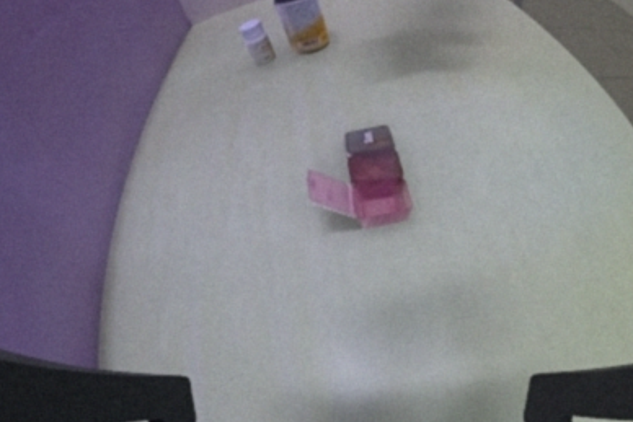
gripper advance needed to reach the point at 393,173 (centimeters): 15.6
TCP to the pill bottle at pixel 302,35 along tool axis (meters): 0.246
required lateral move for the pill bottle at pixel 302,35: left
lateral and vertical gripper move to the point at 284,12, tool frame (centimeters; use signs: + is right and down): [-8.4, -31.4]
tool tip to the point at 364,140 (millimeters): 214
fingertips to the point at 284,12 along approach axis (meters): 0.216
